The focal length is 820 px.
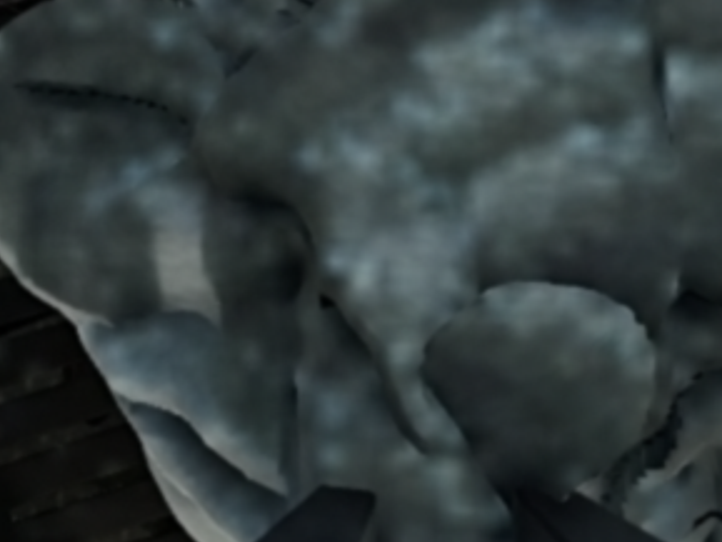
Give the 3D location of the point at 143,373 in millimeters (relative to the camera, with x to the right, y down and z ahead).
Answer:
(-36, 17, 136)

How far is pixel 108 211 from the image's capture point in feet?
0.428

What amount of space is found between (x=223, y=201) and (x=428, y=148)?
0.038 metres

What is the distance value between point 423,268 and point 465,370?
0.014 m

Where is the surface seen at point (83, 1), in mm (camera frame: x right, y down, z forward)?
(-48, -47, 147)

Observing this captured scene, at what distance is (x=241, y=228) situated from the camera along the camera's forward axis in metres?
0.124

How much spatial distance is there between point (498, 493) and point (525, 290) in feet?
0.081

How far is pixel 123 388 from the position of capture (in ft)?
0.446

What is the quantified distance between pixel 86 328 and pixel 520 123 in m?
0.091

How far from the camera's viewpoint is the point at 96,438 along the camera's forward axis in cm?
35.2

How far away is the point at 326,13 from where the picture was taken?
10.7cm

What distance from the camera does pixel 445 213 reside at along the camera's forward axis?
10.1 centimetres

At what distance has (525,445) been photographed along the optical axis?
0.091 meters

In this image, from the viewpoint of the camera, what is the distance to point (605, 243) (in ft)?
0.311

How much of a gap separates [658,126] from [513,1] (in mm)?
24

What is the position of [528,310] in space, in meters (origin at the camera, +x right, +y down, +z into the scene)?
(0.018, 0.004, 0.088)

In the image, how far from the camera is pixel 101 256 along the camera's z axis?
5.14 inches

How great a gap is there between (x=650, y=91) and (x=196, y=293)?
7.4cm
